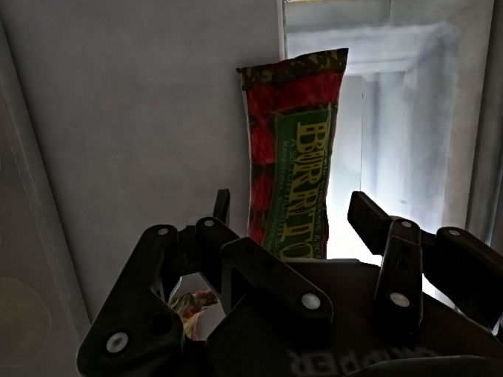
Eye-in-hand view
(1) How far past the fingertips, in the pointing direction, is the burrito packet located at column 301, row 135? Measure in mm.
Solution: 6 mm.
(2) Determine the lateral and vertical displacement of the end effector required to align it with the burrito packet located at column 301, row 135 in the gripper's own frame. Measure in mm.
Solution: Right 9 mm, up 40 mm.
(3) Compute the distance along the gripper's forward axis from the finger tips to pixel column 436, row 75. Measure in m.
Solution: 0.165 m.
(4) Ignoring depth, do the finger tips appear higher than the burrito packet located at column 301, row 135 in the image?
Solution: No.
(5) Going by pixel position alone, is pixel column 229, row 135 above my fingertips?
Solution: Yes.
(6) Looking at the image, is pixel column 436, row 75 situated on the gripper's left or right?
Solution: Right.
